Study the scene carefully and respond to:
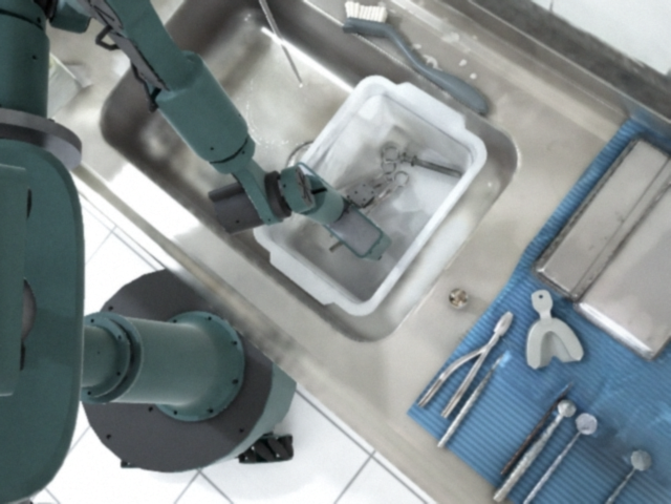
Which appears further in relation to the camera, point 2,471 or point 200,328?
point 200,328

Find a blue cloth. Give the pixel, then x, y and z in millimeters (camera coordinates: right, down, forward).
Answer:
[496, 415], at (193, 195, 792)

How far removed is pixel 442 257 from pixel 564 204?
207 millimetres

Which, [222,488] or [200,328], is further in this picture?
[222,488]

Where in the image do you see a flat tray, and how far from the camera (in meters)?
(629, 173), 0.797 meters

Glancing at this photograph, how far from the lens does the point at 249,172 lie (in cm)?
67.6

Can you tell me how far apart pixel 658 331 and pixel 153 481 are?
143.9cm

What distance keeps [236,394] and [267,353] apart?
0.68m

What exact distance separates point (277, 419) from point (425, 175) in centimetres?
86.2

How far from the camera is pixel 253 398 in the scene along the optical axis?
1.49m

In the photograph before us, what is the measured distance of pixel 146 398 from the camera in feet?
4.06

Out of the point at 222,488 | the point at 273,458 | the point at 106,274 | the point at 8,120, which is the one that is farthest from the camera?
the point at 106,274

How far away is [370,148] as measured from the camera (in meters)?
1.03

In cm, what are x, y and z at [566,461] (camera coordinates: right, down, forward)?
(26.8, 24.3, 76.7)

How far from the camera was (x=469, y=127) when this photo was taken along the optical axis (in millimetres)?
930

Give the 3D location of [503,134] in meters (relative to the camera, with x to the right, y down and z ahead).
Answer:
(0.221, -0.153, 0.868)

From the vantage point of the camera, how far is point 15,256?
0.43 meters

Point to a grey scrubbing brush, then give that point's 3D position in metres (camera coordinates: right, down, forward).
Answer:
(366, 19), at (0.042, -0.318, 0.905)

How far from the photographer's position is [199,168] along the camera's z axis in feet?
3.56

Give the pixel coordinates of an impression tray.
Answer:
[562,338]

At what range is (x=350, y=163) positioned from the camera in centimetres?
102.7
